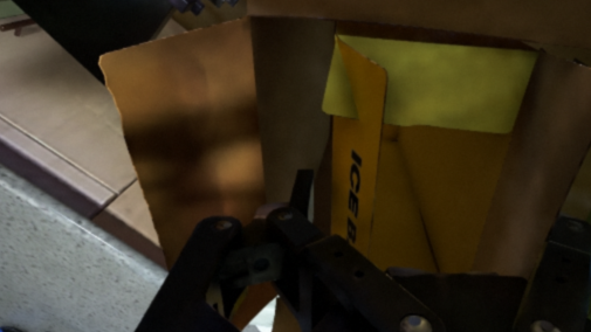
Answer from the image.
the spot at pixel <77, 202> or the spot at pixel <558, 39> nearer to camera
the spot at pixel <558, 39>
Would you say the spot at pixel <290, 212> or the spot at pixel <62, 322> is farther from the camera?
the spot at pixel <62, 322>
Estimate depth: the spot at pixel <512, 110>.
117 mm
how far is the spot at pixel <512, 110> from the spot at pixel <290, 212> in real life
80 mm
How far into the scene is the spot at pixel <590, 248>, counting from the camera?
99 mm
Depth reading at the spot at pixel <583, 1>?
103 mm
